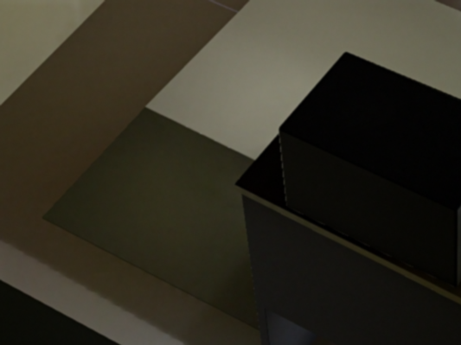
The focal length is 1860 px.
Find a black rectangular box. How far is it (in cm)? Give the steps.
Pixel: (407, 201)
Edges: (358, 241), (426, 86)
Apparent size = sqrt((426 - 358)**2 + (241 - 86)**2) = 169 px
Physical size ~ 40.1 cm
Distance = focal length * physical size / apparent size = 1860 * 40.1 / 169 = 441.3 cm
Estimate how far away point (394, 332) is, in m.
4.64
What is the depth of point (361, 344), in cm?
478.6
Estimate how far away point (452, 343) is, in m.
4.52
